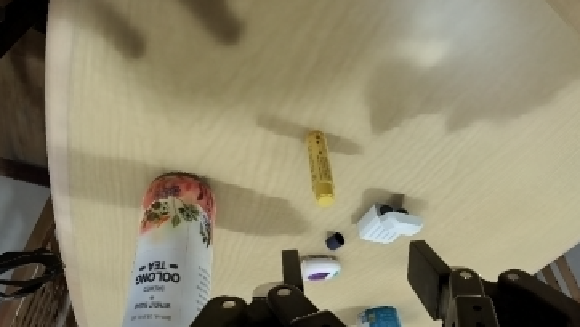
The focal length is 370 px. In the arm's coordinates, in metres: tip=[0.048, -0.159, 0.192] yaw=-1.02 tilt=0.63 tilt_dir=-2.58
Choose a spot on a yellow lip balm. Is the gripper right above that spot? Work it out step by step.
Yellow lip balm: pixel (322, 189)
Where the gripper would land: (320, 95)
Error right in the picture ~ -0.004 m
Error up in the picture ~ -0.034 m
Picture right, in the arm's axes = (cos(yaw), sin(yaw)) = (cos(-1.02), sin(-1.02)) = (0.523, -0.852)
Picture up, in the arm's axes = (-sin(yaw), cos(yaw)) = (0.852, 0.523)
Move = error right * picture right + error up * picture up = -0.004 * (0.523, -0.852) + (-0.034) * (0.852, 0.523) = (-0.031, -0.014) m
New position = tip + move = (0.048, -0.159) + (-0.031, -0.014) = (0.017, -0.173) m
Length of the move = sqrt((-0.031)**2 + (-0.014)**2) = 0.034 m
Lined up (within 0.02 m)? 0.034 >= 0.02, so no
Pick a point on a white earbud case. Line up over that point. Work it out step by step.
White earbud case: pixel (378, 228)
Where the gripper would land: (320, 95)
Error right in the picture ~ 0.062 m
Error up in the picture ~ -0.145 m
Picture right, in the arm's axes = (cos(yaw), sin(yaw)) = (cos(-1.02), sin(-1.02)) = (0.523, -0.852)
Picture up, in the arm's axes = (-sin(yaw), cos(yaw)) = (0.852, 0.523)
Move = error right * picture right + error up * picture up = 0.062 * (0.523, -0.852) + (-0.145) * (0.852, 0.523) = (-0.091, -0.129) m
New position = tip + move = (0.048, -0.159) + (-0.091, -0.129) = (-0.043, -0.288) m
Length of the move = sqrt((-0.091)**2 + (-0.129)**2) = 0.158 m
Lined up to begin with (within 0.02 m)? 0.158 >= 0.02, so no
